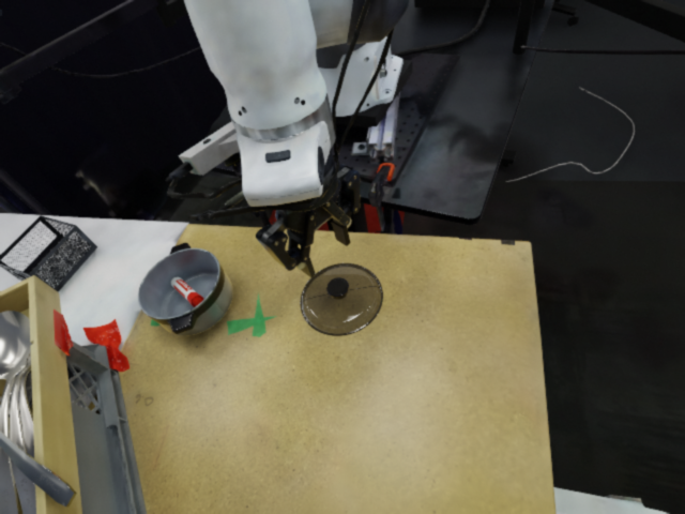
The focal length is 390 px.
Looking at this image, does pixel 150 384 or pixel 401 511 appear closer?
pixel 401 511

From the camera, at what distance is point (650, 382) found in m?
1.09

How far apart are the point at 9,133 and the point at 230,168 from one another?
1022 millimetres

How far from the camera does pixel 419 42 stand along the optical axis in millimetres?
1006

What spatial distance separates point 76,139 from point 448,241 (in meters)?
1.55

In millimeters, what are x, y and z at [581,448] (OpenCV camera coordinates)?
(634, 506, 1024)

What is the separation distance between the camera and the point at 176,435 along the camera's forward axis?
1.609 ft

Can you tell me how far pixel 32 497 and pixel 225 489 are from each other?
0.591 ft

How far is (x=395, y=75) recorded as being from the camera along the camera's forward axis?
2.496 ft

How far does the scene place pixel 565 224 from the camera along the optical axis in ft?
4.82

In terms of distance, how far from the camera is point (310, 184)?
303 millimetres

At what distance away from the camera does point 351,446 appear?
448 millimetres

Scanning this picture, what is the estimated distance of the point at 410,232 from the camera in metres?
1.57

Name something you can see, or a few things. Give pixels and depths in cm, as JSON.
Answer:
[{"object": "transparent pot lid", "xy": [351, 285], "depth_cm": 56.0}, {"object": "black mesh basket", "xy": [40, 265], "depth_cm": 64.0}, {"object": "silver spoon", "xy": [57, 485], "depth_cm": 31.7}, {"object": "grey pot", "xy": [198, 317], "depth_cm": 54.7}]

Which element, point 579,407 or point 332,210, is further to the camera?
point 579,407

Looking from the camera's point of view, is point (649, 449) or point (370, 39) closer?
point (370, 39)

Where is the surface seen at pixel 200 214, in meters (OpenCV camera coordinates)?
(-0.118, -0.035, 0.321)

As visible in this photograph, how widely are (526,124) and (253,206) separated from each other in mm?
1909
